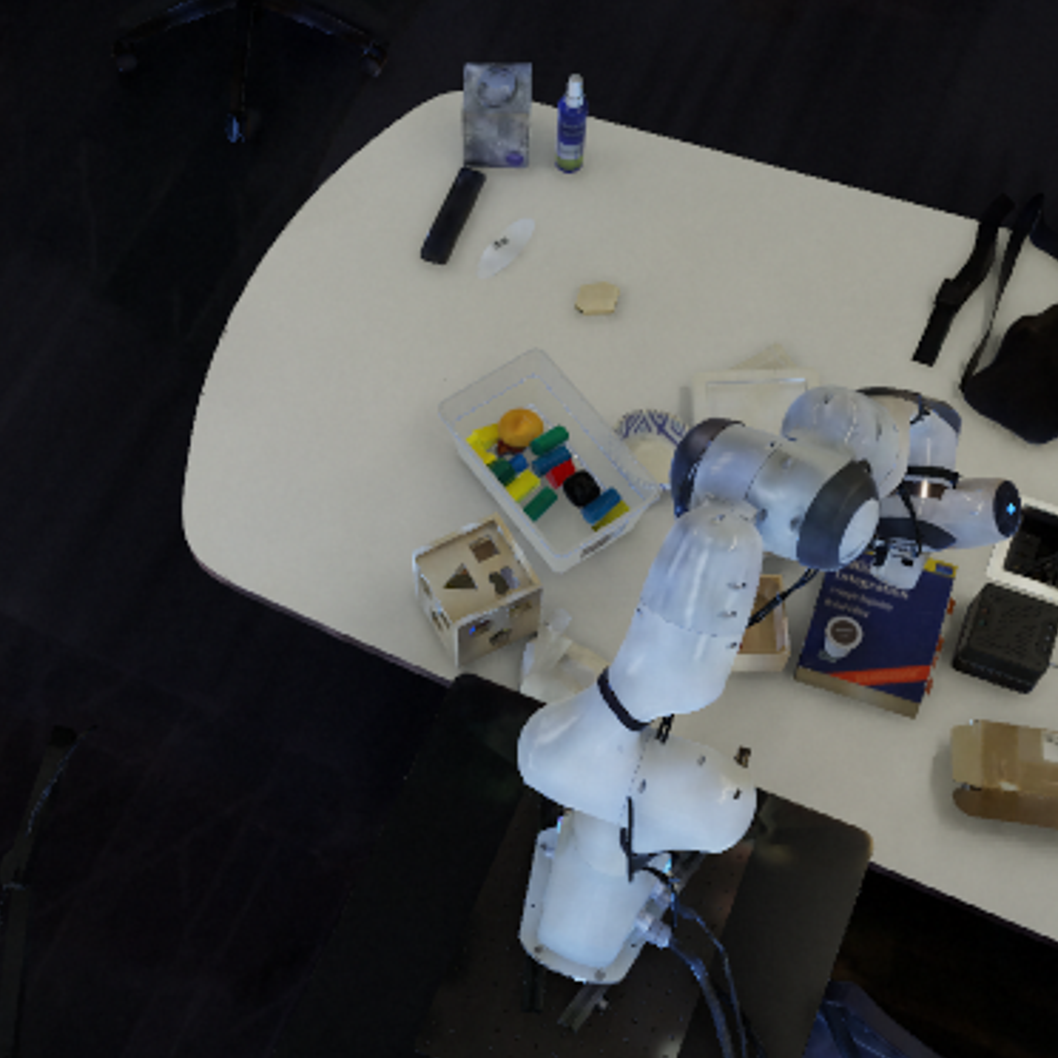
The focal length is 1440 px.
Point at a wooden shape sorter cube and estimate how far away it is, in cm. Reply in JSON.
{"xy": [465, 561], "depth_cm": 209.6}
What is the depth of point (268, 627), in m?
3.044
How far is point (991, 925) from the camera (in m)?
2.283
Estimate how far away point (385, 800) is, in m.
2.886
